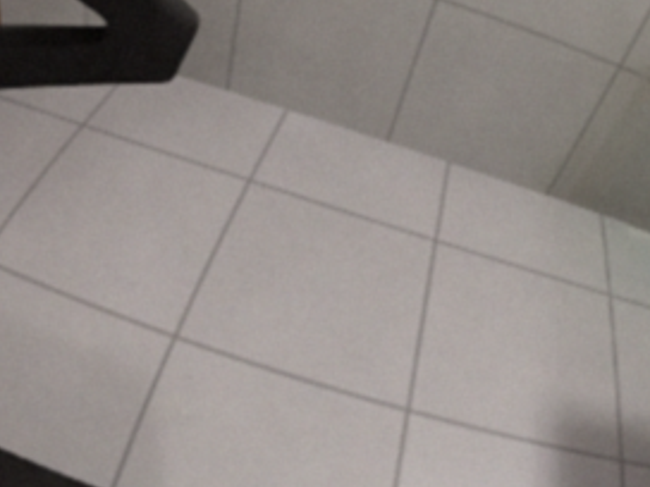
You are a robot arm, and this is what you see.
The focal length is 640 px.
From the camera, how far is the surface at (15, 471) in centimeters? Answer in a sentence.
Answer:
The surface at (15, 471) has a depth from the camera of 68.0 cm.
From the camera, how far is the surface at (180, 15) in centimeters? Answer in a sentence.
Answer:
The surface at (180, 15) has a depth from the camera of 10.1 cm.
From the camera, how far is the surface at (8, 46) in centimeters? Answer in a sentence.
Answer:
The surface at (8, 46) has a depth from the camera of 9.8 cm.
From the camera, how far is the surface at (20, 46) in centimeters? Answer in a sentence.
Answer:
The surface at (20, 46) has a depth from the camera of 9.9 cm.
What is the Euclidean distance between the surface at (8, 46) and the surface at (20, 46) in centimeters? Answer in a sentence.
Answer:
The segment joining the surface at (8, 46) and the surface at (20, 46) has a length of 0.2 cm.
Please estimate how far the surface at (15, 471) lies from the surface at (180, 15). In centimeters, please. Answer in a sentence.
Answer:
The direct distance between the surface at (15, 471) and the surface at (180, 15) works out to 74.7 cm.
